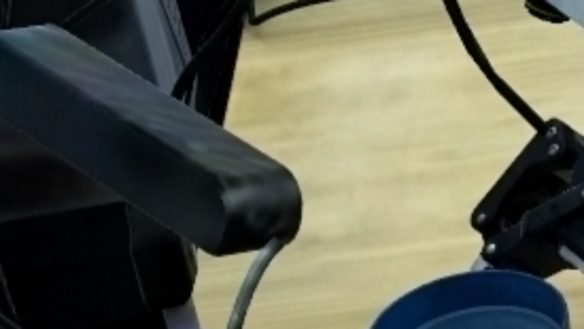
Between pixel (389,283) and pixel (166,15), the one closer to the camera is pixel (389,283).
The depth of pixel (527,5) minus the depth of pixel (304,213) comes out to -0.3 m.
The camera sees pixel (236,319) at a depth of 1.6 m.
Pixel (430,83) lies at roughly 2.3 m from the camera.
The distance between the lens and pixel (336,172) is 2.2 m.
